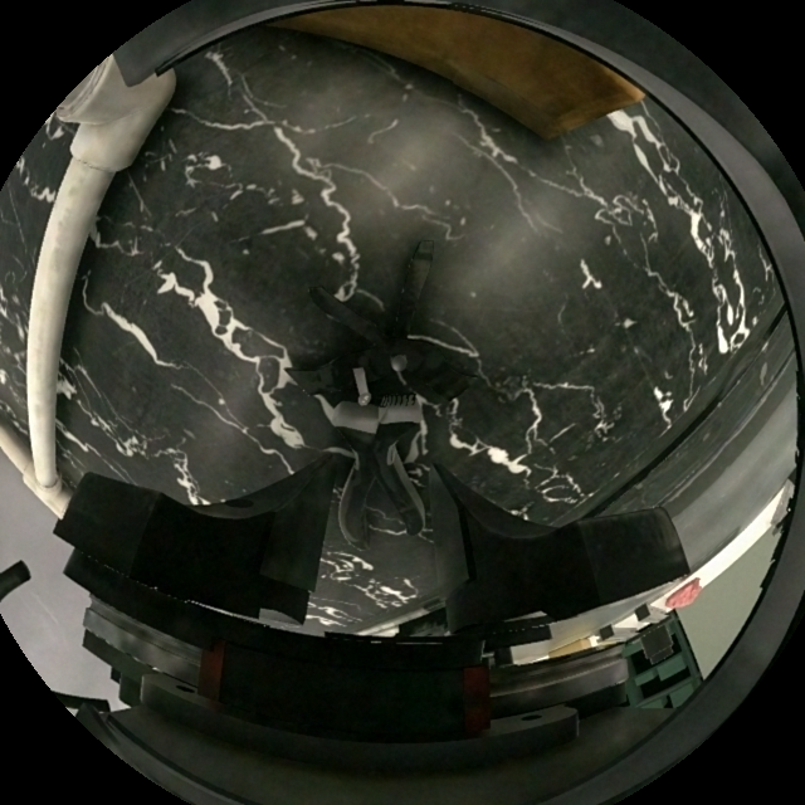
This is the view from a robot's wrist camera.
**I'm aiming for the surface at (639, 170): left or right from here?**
My answer: right.

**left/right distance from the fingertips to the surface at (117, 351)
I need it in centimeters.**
It comes to 15.0 centimeters left.

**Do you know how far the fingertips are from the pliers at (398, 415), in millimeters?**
24 millimeters from the fingertips.

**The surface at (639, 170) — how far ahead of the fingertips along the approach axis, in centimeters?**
Estimated 5.4 centimeters.

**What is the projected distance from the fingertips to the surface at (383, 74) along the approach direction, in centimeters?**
It's 5.6 centimeters.

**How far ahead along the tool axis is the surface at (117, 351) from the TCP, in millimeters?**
Estimated 22 millimeters.

